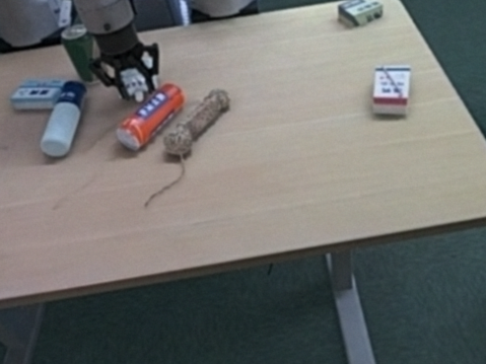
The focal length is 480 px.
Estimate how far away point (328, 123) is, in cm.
87.2
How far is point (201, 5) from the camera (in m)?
1.192
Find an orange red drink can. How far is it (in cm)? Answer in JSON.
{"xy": [161, 109], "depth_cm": 89.1}
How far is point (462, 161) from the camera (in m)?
0.771
